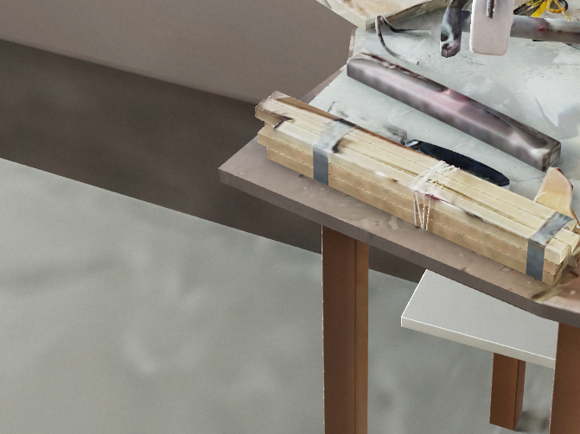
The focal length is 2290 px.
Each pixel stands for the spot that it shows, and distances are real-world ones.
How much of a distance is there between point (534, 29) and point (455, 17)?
0.257 feet

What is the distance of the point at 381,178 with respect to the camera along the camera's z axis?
6.859 ft

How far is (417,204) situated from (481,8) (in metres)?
0.193

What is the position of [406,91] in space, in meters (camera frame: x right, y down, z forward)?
(0.113, -0.122, 2.214)

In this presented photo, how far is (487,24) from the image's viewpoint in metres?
2.112

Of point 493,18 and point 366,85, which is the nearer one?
point 493,18

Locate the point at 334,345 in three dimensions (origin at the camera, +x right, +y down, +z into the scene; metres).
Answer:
(0.045, 0.129, 2.293)

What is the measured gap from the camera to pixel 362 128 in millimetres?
2139

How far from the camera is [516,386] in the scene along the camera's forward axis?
3.010 metres

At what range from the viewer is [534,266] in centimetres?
203.6

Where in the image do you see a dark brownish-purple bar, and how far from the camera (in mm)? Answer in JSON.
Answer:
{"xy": [532, 143], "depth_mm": 2150}

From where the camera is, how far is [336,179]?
83.89 inches

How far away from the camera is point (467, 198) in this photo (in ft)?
6.769

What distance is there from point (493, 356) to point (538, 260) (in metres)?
0.973

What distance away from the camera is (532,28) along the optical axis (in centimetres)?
221.9

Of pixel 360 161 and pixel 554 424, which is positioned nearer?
pixel 360 161

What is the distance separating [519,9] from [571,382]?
1.309 ft

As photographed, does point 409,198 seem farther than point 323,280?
No
